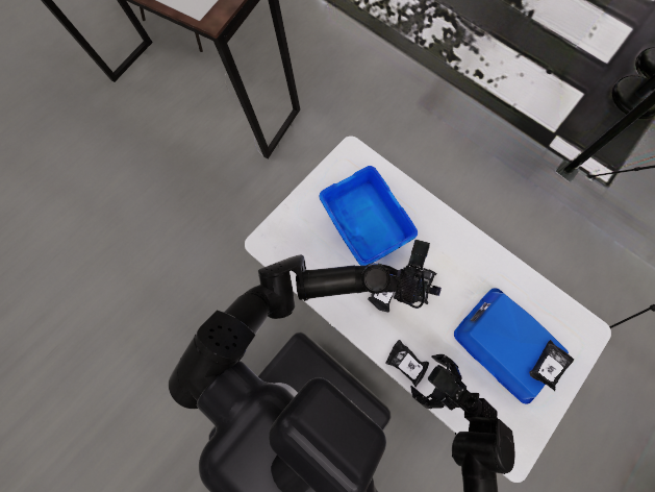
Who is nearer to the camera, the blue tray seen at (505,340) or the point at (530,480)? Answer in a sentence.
Between the point at (530,480) and the blue tray seen at (505,340), the nearer to the camera turns out to be the blue tray seen at (505,340).
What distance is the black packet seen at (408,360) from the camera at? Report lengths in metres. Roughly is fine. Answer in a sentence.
The camera is separated from the black packet seen at (408,360) by 1.2 m.
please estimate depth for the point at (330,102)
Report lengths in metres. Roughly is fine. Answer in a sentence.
The distance between the camera and the point at (330,102) comes out to 2.4 m.
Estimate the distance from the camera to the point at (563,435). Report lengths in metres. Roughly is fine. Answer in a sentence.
The point at (563,435) lies at roughly 1.8 m from the camera.
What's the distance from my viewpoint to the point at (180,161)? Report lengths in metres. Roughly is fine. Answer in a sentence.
From where the picture was taken, the point at (180,161) is about 2.3 m away.
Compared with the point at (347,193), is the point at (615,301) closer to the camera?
no
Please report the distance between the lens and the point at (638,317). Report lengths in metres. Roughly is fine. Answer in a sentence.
The distance between the lens and the point at (638,317) is 1.9 m.
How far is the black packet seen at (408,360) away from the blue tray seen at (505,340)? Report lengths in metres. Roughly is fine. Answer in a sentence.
The distance from the black packet seen at (408,360) to the blue tray seen at (505,340) is 0.3 m.
